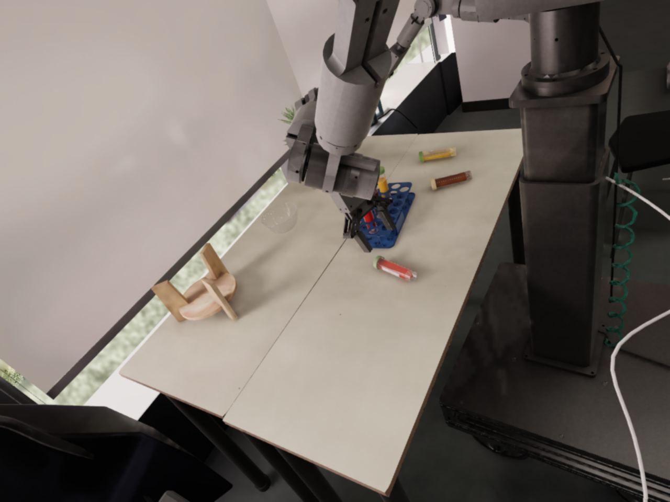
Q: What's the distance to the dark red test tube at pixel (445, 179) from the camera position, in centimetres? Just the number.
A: 130.5
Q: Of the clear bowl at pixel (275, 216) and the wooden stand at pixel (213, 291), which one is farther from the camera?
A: clear bowl
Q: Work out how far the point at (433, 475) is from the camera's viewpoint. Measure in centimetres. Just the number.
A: 146.6
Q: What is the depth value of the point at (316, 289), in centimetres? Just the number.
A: 115.7
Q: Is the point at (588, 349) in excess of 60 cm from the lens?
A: Yes
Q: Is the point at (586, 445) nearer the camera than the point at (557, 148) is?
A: No
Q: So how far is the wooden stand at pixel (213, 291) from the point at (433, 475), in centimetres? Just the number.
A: 97.4
